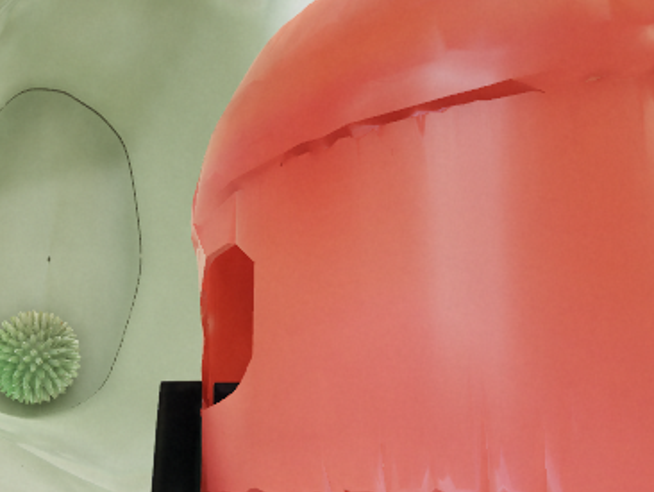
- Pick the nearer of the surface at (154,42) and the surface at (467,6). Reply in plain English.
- Comparing the surface at (154,42) and the surface at (467,6), the smaller distance from the camera belongs to the surface at (467,6).
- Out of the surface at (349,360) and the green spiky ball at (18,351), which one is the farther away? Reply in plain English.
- Depth comparison of the surface at (349,360) and the green spiky ball at (18,351): the farther is the green spiky ball at (18,351).
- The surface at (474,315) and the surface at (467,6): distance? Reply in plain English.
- The actual distance between the surface at (474,315) and the surface at (467,6) is close to 3.5 cm.
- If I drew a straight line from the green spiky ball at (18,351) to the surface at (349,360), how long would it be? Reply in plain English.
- As the crow flies, the green spiky ball at (18,351) to the surface at (349,360) is 29.5 cm.
